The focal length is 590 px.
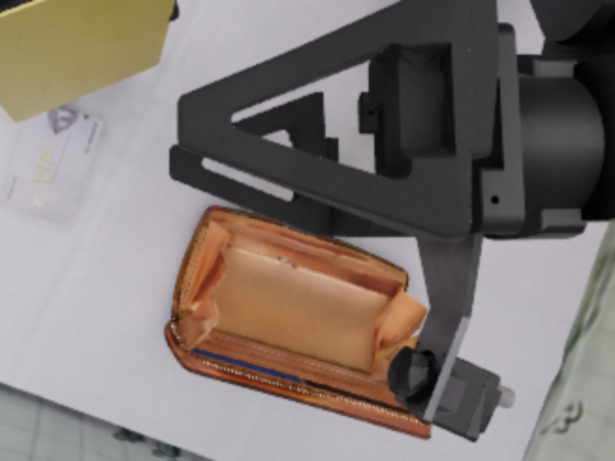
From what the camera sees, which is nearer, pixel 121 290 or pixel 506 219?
pixel 506 219

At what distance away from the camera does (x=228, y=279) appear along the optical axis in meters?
0.473

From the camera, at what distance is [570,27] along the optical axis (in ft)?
0.808

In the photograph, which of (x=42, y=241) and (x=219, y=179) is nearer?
(x=219, y=179)

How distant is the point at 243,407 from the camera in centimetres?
51.2

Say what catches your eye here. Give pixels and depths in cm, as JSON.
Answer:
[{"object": "yellow card", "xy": [10, 53], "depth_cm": 12.9}, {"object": "brown zip wallet", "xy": [337, 311], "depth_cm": 50.9}, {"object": "silver card", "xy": [47, 162], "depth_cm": 42.0}]

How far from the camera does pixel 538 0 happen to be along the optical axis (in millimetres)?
273

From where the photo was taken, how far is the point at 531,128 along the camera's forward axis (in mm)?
212

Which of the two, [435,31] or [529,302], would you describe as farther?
[529,302]

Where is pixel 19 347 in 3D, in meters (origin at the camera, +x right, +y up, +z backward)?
(-0.223, -0.091, -0.434)

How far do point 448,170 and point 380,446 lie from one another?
1.523ft

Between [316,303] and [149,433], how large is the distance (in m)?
0.174

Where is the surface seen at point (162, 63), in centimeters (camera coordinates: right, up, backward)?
(-11.5, 13.2, -44.6)

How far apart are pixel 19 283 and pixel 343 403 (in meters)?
0.254

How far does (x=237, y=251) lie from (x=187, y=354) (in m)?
0.105

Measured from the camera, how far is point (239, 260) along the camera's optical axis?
47.3 cm

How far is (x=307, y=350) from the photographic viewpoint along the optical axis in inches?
20.07

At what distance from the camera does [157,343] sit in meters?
0.475
